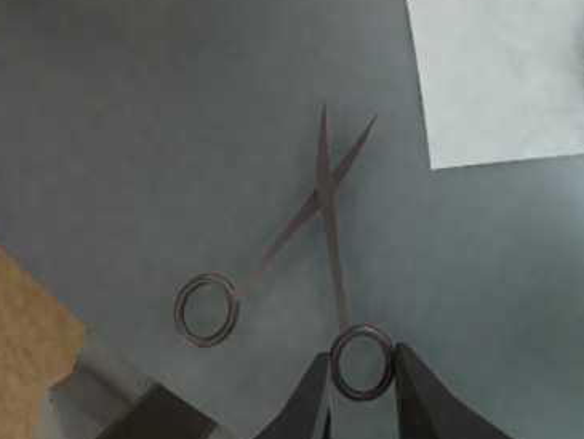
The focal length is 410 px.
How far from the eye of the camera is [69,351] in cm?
104.0

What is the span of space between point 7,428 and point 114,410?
966 mm

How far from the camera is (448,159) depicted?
0.12 meters

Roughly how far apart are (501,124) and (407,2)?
0.168 ft

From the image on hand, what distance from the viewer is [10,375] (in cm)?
111.1

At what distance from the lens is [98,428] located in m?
0.61

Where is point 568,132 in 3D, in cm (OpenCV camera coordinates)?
(9.1, -3.1, 11.4)

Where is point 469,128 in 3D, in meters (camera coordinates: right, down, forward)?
(0.056, -0.030, 0.121)

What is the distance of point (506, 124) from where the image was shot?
119mm

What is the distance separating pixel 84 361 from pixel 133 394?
0.13 metres

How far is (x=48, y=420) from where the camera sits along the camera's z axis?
2.018 feet

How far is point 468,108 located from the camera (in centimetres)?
12.1

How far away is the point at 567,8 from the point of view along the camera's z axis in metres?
0.11

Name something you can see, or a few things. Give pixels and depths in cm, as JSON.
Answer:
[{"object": "small scissors", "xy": [320, 201], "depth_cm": 10.5}]

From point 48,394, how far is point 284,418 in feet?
2.52
